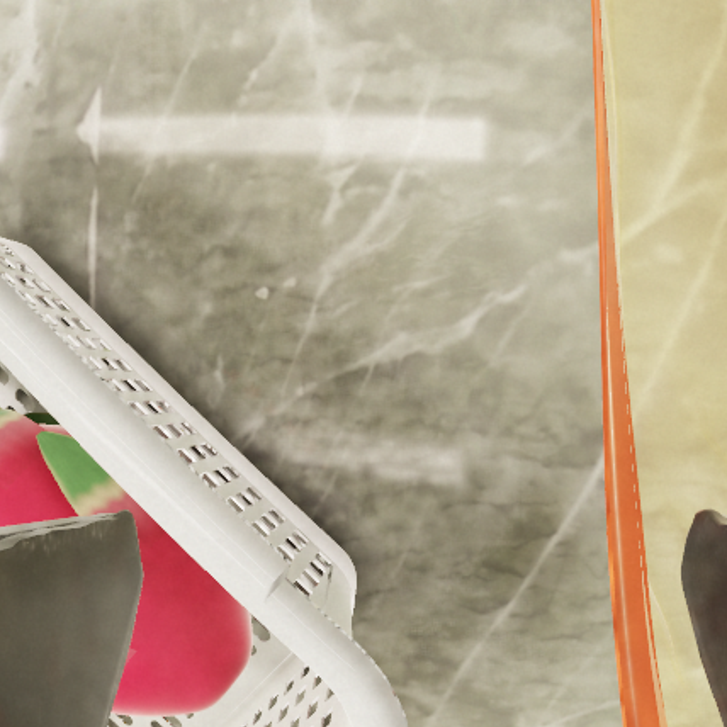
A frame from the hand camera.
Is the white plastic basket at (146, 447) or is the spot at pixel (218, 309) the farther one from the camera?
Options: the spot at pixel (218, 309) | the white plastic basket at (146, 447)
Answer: the spot at pixel (218, 309)
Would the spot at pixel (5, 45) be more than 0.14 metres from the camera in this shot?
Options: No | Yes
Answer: Yes
